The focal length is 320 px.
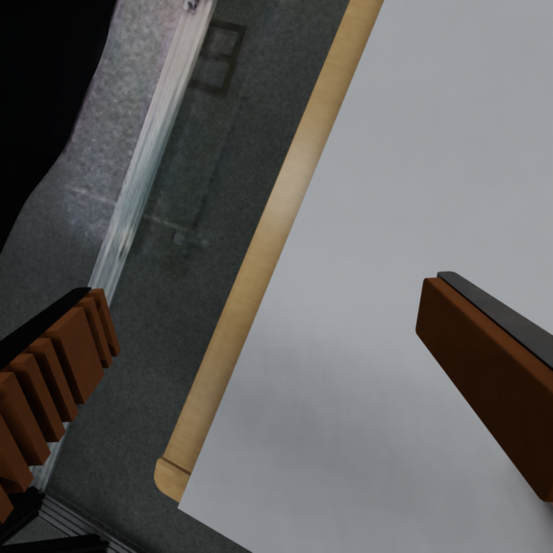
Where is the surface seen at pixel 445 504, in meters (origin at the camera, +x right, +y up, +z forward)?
(0.127, -0.171, 0.241)

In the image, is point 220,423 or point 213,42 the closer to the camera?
point 220,423

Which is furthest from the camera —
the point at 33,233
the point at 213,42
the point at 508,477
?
the point at 33,233

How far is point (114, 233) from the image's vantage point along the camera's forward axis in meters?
0.932

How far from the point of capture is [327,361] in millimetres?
255

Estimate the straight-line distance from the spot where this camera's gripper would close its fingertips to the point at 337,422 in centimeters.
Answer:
21.8

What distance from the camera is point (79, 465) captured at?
0.986 m

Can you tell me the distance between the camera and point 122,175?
3.098 ft

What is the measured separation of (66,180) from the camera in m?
0.980

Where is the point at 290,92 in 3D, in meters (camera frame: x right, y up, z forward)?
(0.036, 0.488, 0.848)

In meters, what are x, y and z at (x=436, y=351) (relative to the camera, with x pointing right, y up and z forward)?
(0.032, -0.015, 0.065)

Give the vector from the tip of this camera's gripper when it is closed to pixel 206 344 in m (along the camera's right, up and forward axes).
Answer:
(-0.196, -0.184, 0.832)

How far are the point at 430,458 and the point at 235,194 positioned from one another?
0.769 meters

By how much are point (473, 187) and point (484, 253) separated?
0.160ft

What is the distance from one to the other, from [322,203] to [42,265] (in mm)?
1070

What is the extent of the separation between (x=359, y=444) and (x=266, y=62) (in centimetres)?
93.5

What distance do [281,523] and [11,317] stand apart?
3.752ft

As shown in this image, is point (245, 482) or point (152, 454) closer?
point (245, 482)

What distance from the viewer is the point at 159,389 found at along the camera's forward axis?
0.932m

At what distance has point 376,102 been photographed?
0.805ft

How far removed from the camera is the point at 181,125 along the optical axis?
0.907 metres

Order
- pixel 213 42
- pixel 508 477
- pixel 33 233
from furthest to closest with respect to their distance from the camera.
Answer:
pixel 33 233 → pixel 213 42 → pixel 508 477

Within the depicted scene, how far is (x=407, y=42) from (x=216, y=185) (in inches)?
27.78

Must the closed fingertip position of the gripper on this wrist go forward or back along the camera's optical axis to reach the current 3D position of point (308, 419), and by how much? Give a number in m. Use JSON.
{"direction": "forward", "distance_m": 0.187}

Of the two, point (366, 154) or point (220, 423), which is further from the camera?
point (220, 423)

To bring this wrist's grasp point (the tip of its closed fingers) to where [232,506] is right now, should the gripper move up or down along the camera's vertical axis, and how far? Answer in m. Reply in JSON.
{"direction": "down", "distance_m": 0.187}

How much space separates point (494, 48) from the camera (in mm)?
230
